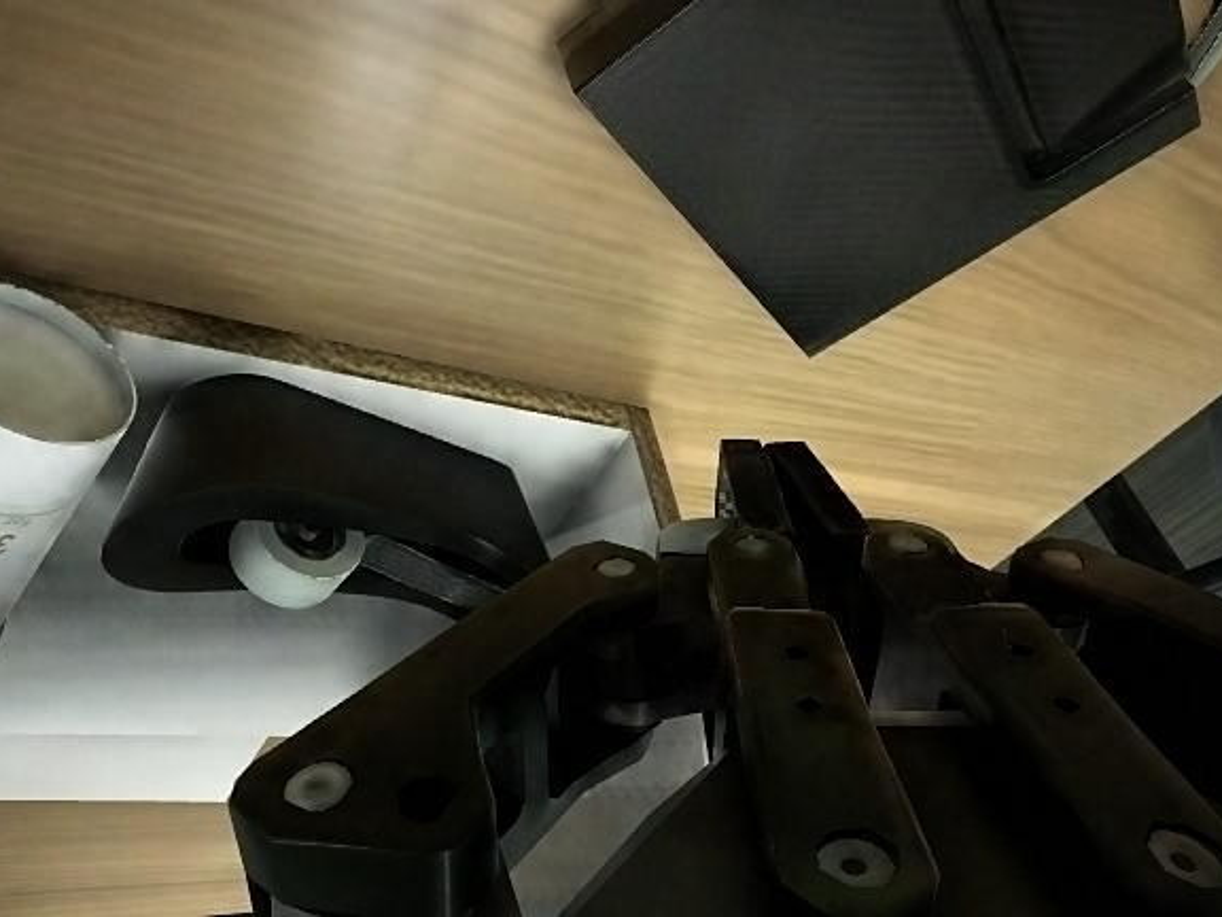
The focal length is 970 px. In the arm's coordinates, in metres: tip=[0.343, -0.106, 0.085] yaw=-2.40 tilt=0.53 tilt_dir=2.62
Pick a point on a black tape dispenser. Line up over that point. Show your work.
Black tape dispenser: at (295, 463)
Where the gripper would land: (603, 71)
Error right in the image ≈ -0.102 m
Error up in the image ≈ -0.107 m
Image right, in the arm's axes = (cos(yaw), sin(yaw)) = (cos(-2.40), sin(-2.40)) = (-0.737, -0.675)
Image up, in the arm's axes = (-sin(yaw), cos(yaw)) = (0.675, -0.737)
Move = error right × image right + error up × image up = -0.102 × (-0.737, -0.675) + (-0.107) × (0.675, -0.737) = (0.003, 0.148) m
Goal = tip + move = (0.343, -0.106) + (0.003, 0.148) = (0.346, 0.042) m
Length of the move = √(0.003² + 0.148²) = 0.148 m
Lined up before moving (within 0.02 m)? 0.148 ≥ 0.02, so no
